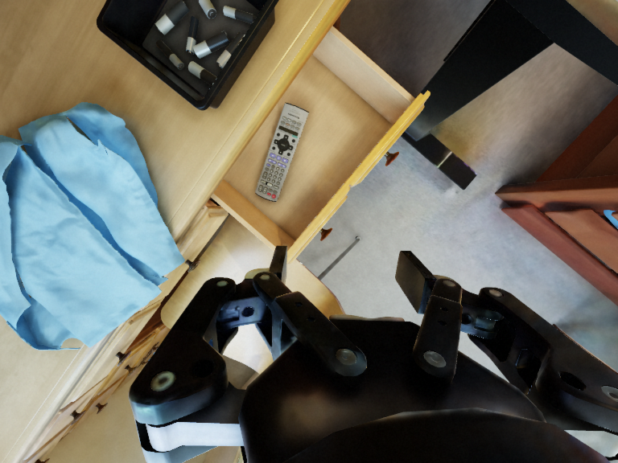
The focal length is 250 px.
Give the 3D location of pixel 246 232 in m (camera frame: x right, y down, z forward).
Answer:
(-0.181, 0.004, 0.733)

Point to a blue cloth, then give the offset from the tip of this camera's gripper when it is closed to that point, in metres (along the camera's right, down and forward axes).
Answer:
(108, 231), offset (-0.333, -0.017, 0.218)

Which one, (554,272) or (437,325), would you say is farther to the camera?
(554,272)

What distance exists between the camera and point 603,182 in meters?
0.643

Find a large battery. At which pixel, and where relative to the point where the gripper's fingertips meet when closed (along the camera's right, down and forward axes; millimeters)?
[177,15], offset (-198, -308, 166)

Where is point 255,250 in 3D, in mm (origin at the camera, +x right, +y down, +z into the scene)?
(-158, 56, 743)

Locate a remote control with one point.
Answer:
(266,183)

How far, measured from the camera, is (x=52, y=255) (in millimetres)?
374

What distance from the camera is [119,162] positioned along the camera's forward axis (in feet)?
1.070

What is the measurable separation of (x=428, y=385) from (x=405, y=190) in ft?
3.619

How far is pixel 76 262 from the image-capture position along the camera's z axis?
37.7 centimetres

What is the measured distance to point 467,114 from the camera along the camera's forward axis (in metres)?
1.023

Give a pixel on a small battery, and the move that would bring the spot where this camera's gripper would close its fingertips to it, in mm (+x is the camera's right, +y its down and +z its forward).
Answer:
(250, 17), offset (-98, -299, 158)

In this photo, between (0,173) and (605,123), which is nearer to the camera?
(0,173)

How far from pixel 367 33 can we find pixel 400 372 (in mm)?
1280

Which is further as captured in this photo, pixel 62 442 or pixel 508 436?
pixel 62 442

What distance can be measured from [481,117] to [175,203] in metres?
1.180

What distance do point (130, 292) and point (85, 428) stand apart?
82.9 cm

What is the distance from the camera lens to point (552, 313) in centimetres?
109.5

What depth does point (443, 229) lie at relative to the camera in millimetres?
1089

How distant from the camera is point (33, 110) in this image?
1.272 feet
